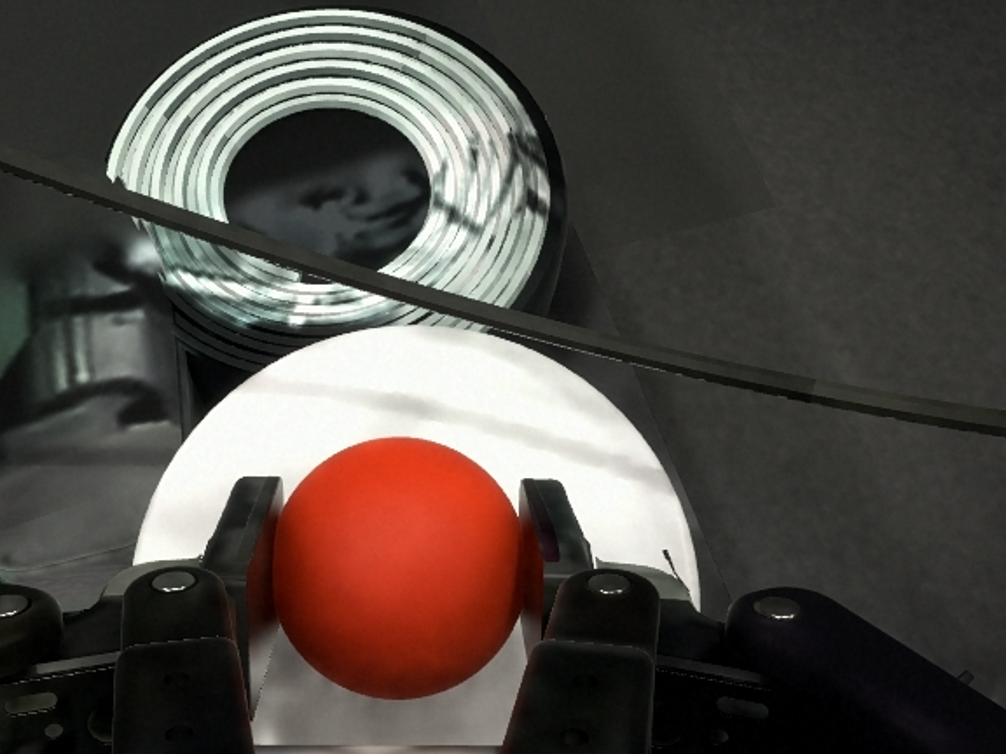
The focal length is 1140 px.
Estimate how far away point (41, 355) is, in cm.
25.8
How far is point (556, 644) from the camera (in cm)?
11.3
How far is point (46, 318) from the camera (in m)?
0.261
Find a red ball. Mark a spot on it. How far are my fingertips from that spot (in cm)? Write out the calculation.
Where the fingertips would meet: pixel (399, 533), depth ≈ 18.3 cm
Red ball: pixel (430, 524), depth ≈ 15.9 cm
Ahead = object depth - fingertip depth = 15.9 - 18.3 = -2.4 cm
Right of the fingertips ≈ 0.5 cm
Down from the fingertips ≈ -0.5 cm
Total distance = √(ahead² + right² + down²) = √((-2.4)² + 0.5² + (-0.5)²) = 2.5 cm
